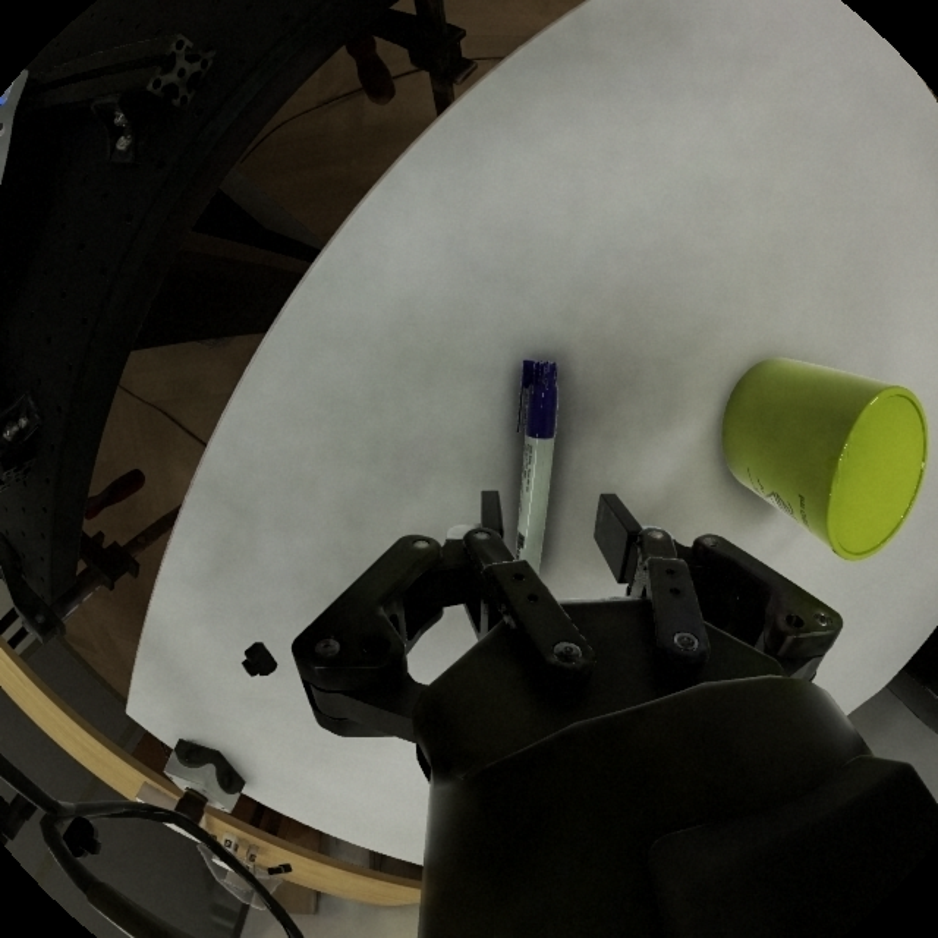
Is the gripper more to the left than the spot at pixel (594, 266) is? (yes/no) yes
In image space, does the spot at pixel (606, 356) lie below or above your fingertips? above
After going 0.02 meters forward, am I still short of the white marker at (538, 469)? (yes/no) yes
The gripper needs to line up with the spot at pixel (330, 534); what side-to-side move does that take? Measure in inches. 4.7 inches left
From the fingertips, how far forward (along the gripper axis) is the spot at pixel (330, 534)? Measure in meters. ~0.056 meters
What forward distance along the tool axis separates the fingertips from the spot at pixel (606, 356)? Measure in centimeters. ~5.3 centimeters
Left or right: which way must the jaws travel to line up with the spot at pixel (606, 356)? right
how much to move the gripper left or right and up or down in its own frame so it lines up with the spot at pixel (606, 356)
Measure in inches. 1.4 inches right; 2.5 inches up
